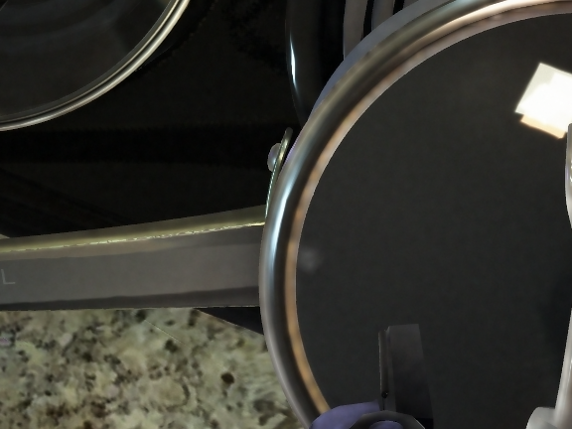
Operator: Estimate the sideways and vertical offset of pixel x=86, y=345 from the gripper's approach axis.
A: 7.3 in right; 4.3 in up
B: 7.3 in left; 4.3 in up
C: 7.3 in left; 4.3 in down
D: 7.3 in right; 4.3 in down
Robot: C
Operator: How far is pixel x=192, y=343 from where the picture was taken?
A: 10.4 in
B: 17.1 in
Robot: B
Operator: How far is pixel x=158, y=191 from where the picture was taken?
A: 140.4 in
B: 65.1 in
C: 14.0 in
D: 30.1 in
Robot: C
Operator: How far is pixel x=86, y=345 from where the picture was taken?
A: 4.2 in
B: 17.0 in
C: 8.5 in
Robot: B
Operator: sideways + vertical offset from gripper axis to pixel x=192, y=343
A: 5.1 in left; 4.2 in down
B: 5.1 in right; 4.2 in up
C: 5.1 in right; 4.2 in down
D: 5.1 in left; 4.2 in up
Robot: A
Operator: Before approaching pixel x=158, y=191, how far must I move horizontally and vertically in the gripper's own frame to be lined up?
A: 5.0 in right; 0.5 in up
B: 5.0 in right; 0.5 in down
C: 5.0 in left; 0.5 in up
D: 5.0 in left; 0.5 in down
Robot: D
